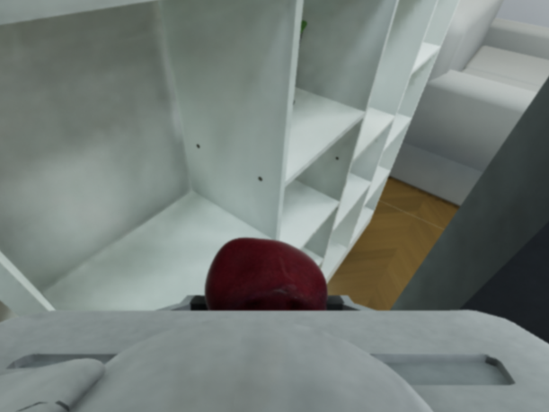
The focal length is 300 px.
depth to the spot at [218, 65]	35.5 centimeters
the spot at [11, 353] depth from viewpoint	9.5 centimeters
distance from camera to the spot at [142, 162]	44.9 centimeters
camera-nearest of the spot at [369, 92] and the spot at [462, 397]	The spot at [462, 397]
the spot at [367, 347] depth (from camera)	9.7 centimeters
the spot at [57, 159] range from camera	34.9 centimeters
